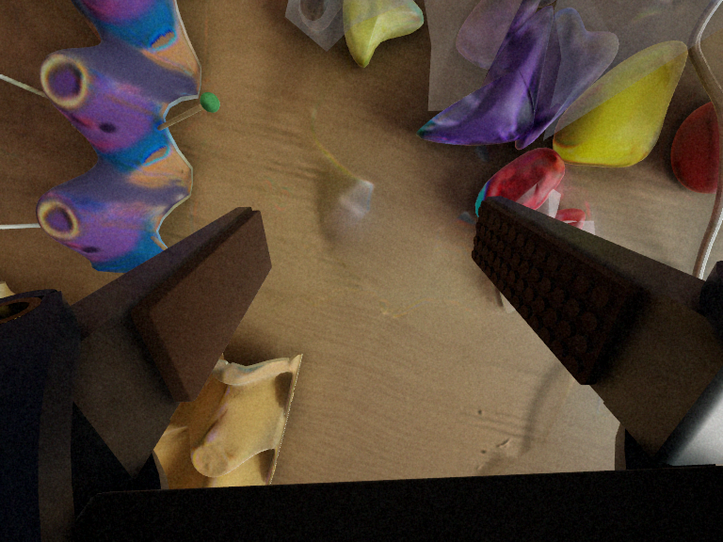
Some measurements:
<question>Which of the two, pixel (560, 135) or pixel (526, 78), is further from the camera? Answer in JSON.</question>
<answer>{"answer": "pixel (560, 135)"}</answer>
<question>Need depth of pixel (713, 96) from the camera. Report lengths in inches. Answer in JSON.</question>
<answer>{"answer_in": 4.8}</answer>
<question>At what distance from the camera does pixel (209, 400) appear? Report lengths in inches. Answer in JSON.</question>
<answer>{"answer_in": 5.9}</answer>
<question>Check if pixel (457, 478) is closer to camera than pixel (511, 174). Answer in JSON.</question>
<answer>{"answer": true}</answer>
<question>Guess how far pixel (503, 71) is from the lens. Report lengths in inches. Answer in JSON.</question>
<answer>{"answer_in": 4.7}</answer>
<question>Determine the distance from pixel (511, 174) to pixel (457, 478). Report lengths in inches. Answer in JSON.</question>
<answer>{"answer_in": 5.8}</answer>
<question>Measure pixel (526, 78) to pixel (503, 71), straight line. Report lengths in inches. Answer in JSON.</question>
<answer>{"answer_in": 0.4}</answer>
